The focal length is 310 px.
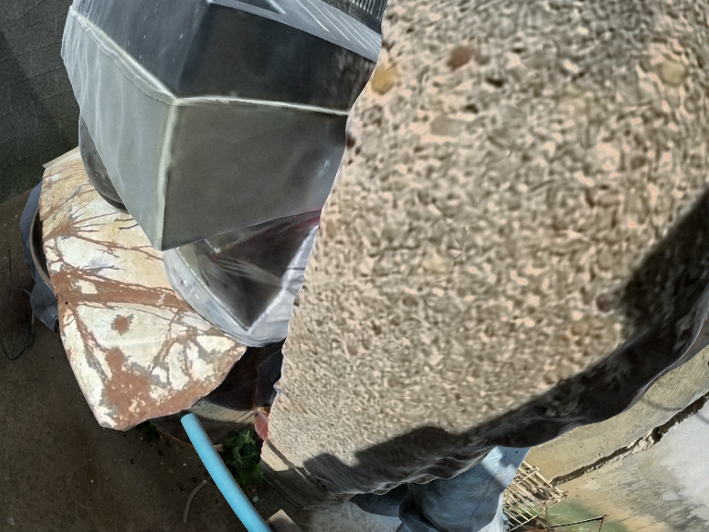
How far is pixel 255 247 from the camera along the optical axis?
250 mm

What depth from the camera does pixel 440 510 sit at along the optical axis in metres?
0.431

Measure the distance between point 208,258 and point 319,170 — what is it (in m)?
0.138

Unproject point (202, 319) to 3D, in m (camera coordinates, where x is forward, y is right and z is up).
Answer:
(0.317, -0.169, -0.059)

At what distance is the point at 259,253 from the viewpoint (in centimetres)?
25.2

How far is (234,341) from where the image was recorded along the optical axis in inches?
12.47

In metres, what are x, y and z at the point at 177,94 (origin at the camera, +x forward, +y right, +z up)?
(0.087, -0.063, 0.061)

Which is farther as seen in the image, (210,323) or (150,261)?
(150,261)

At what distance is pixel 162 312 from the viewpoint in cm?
30.9

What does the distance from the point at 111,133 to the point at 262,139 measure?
0.101m

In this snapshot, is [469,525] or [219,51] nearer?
[219,51]

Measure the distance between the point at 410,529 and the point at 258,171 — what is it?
76.4 cm

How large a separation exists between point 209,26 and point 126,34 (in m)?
0.088

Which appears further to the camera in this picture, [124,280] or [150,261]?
[150,261]

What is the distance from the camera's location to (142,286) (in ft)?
1.056

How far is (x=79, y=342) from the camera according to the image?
0.239 m

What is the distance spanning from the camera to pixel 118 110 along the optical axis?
0.121 meters
